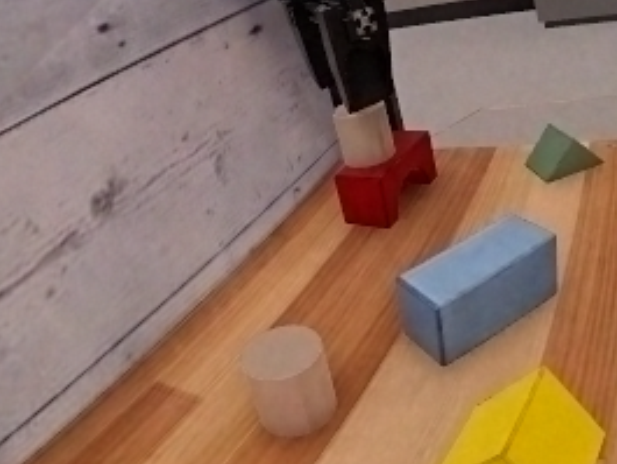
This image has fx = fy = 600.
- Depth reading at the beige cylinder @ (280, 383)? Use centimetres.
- 19.3 centimeters
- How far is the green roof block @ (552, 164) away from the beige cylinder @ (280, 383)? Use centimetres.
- 20.2 centimeters
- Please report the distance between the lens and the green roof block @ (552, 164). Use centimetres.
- 31.1 centimeters
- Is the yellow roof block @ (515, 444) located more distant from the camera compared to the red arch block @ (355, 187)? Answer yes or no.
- no
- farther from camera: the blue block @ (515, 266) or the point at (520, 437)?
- the blue block @ (515, 266)
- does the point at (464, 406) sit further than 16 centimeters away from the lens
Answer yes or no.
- yes
